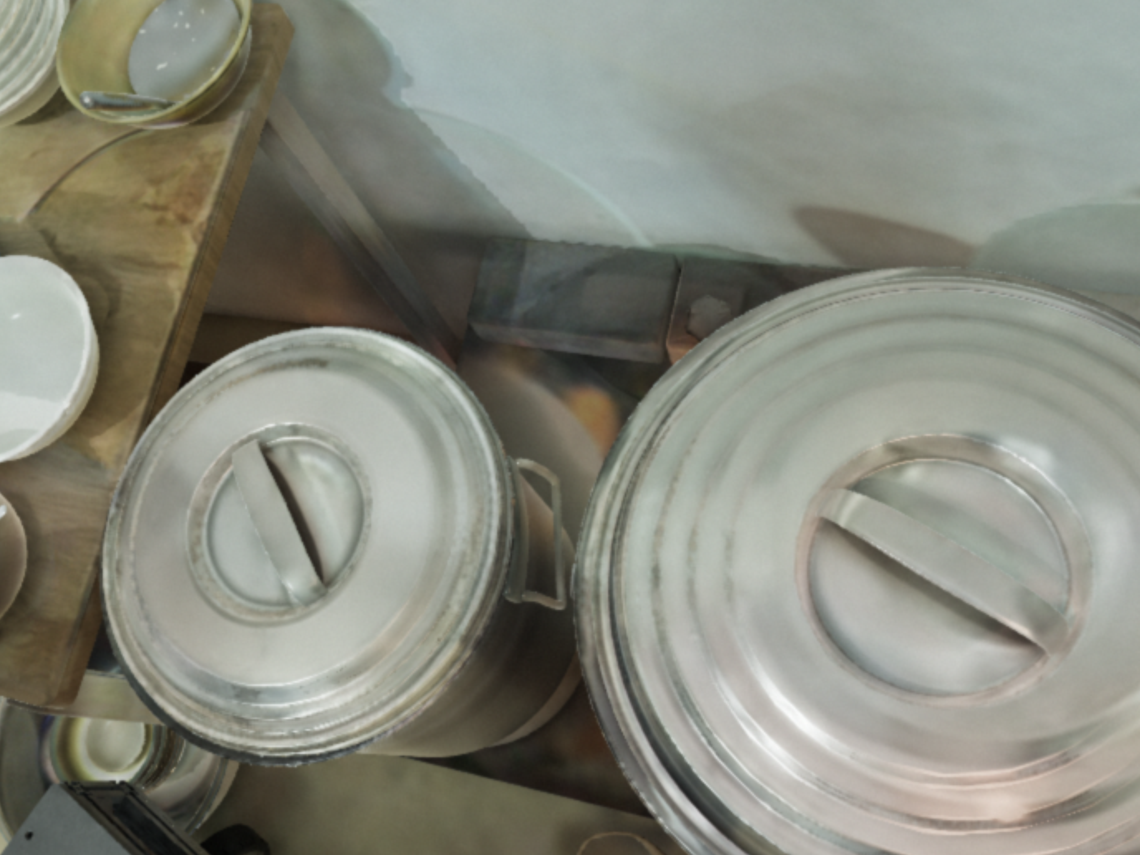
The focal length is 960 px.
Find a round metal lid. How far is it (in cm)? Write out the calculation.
Position in the image: (345, 594)
Endpoints: (151, 697), (464, 384)
Span in pixels = √((464 − 151)² + (697 − 384)²) = 443 px
Physical span ≈ 30.1 cm
Distance from the camera = focal length × physical span / span in pixels = 960 × 30.1 / 443 = 65.2 cm
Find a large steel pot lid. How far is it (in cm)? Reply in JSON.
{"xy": [847, 514], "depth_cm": 51.0}
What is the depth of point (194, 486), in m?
0.667
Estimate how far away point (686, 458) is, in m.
0.561
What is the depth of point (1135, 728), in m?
0.463
